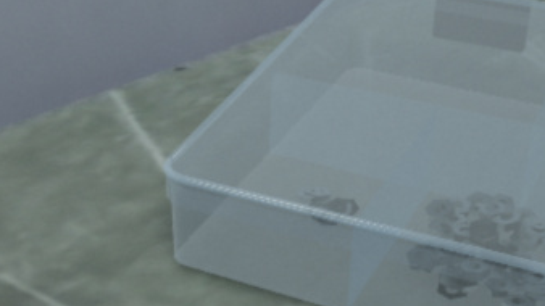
Of point column 145, row 137 and the clear plastic case at column 465, row 224, the one farther from the camera is point column 145, row 137.
From where the picture was taken, point column 115, row 177 is about 37.0 centimeters away.
Of point column 171, row 124 and point column 94, row 271, the camera is farther from point column 171, row 124.
